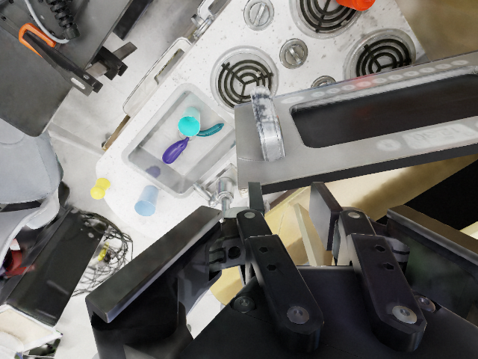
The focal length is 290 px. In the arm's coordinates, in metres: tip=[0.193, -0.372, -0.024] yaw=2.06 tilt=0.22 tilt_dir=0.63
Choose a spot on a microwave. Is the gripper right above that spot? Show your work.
Microwave: pixel (432, 114)
Spot straight below the gripper: (269, 137)
Offset right in the image ≈ 0.147 m
Offset up in the image ≈ 0.003 m
Image right, in the arm's axes = (cos(yaw), sin(yaw)) = (cos(2.06), sin(2.06)) = (-0.470, 0.883)
Image up, in the arm's axes = (-sin(yaw), cos(yaw)) = (-0.883, -0.470)
Move = offset right × image right + offset up × image up = 0.147 × (-0.470, 0.883) + 0.003 × (-0.883, -0.470) = (-0.072, 0.128) m
New position = tip + move = (0.193, -0.372) + (-0.072, 0.128) = (0.121, -0.244) m
Distance to move = √((-0.072)² + 0.128²) = 0.147 m
Lined up (within 0.02 m)? 0.147 ≥ 0.02, so no
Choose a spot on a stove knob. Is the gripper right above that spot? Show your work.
Stove knob: pixel (260, 12)
Spot straight below the gripper: (269, 137)
Offset right in the image ≈ 0.023 m (measured in the arm's xy plane; from this camera angle, the point appears left of the landing spot)
Offset up in the image ≈ 0.049 m
Image right, in the arm's axes = (cos(yaw), sin(yaw)) = (cos(2.06), sin(2.06)) = (-0.470, 0.883)
Image up, in the arm's axes = (-sin(yaw), cos(yaw)) = (-0.883, -0.470)
Move = offset right × image right + offset up × image up = 0.023 × (-0.470, 0.883) + 0.049 × (-0.883, -0.470) = (-0.054, -0.003) m
New position = tip + move = (0.193, -0.372) + (-0.054, -0.003) = (0.139, -0.375) m
Distance to move = √((-0.054)² + (-0.003)²) = 0.054 m
Lined up (within 0.02 m)? 0.054 ≥ 0.02, so no
